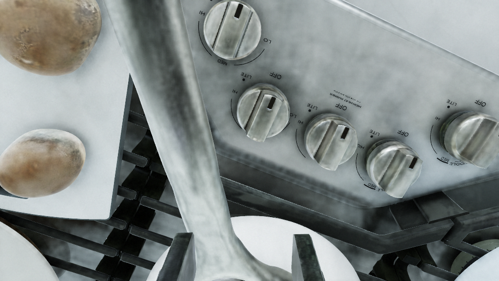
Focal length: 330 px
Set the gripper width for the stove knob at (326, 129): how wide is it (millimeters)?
About 44 mm
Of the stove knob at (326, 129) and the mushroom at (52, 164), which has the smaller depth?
The mushroom
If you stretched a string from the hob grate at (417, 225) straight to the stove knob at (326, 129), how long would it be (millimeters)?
About 135 mm
